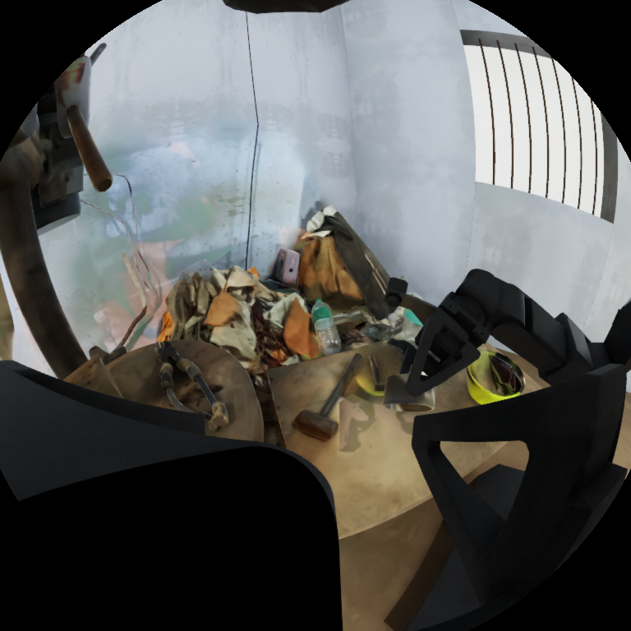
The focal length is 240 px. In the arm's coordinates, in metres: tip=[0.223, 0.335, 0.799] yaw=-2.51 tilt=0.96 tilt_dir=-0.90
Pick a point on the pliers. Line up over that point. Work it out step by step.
Pliers: at (195, 373)
Going straight down, the gripper lands at: (330, 551)
Error right in the image ≈ -0.165 m
Error up in the image ≈ 0.161 m
Image right, in the arm's axes = (cos(yaw), sin(yaw)) = (cos(-2.51), sin(-2.51)) = (-0.807, -0.590)
Image up, in the arm's axes = (-sin(yaw), cos(yaw)) = (0.590, -0.807)
Move = error right × image right + error up × image up = -0.165 × (-0.807, -0.590) + 0.161 × (0.590, -0.807) = (0.228, -0.033) m
Target = tip + move = (0.223, 0.335) + (0.228, -0.033) = (0.451, 0.302) m
Length of the move = √(0.228² + (-0.033)²) = 0.230 m
Lined up before moving (within 0.02 m)? 0.230 ≥ 0.02, so no
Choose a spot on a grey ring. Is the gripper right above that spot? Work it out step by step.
Grey ring: at (399, 402)
Going straight down, the gripper lands at: (330, 551)
Error right in the image ≈ 0.077 m
Error up in the image ≈ 0.086 m
Image right, in the arm's axes = (cos(yaw), sin(yaw)) = (cos(-2.51), sin(-2.51)) = (-0.807, -0.590)
Image up, in the arm's axes = (-sin(yaw), cos(yaw)) = (0.590, -0.807)
Move = error right × image right + error up × image up = 0.077 × (-0.807, -0.590) + 0.086 × (0.590, -0.807) = (-0.011, -0.115) m
Target = tip + move = (0.223, 0.335) + (-0.011, -0.115) = (0.212, 0.220) m
Length of the move = √((-0.011)² + (-0.115)²) = 0.116 m
Lined up (within 0.02 m)? 0.116 ≥ 0.02, so no
